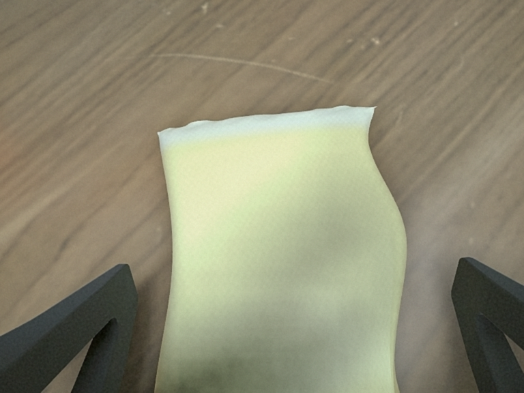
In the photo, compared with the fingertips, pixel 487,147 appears higher.
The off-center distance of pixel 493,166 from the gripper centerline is 0.07 m to the right.
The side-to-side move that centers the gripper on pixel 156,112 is 0.05 m to the left.
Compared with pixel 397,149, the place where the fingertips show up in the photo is lower.
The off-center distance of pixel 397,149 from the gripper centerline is 0.04 m to the right.
